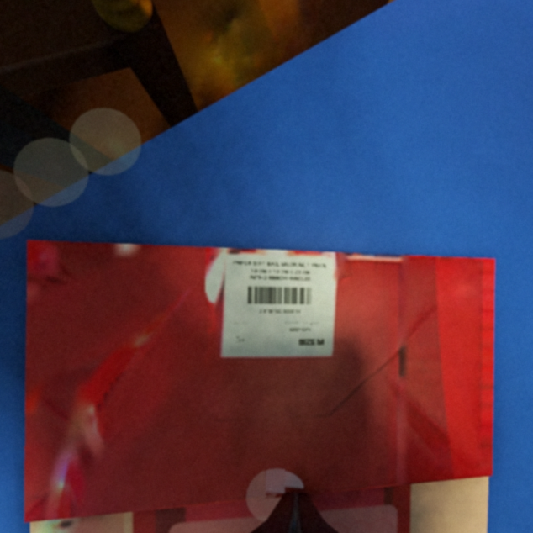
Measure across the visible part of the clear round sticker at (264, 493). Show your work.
Actual size ~ 2.2 cm
Endpoints: (248, 508), (290, 472)
Apparent size = sqrt((290 - 248)**2 + (508 - 472)**2) = 55 px
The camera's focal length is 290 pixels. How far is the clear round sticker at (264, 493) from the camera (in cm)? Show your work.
Distance = focal length * actual size / apparent size = 290 * 2.2 / 55 = 11.6 cm
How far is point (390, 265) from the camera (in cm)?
12.8
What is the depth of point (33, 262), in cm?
11.0
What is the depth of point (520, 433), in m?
0.14
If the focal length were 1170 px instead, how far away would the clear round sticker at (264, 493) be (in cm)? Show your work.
Distance = focal length * actual size / apparent size = 1170 * 2.2 / 55 = 46.8 cm
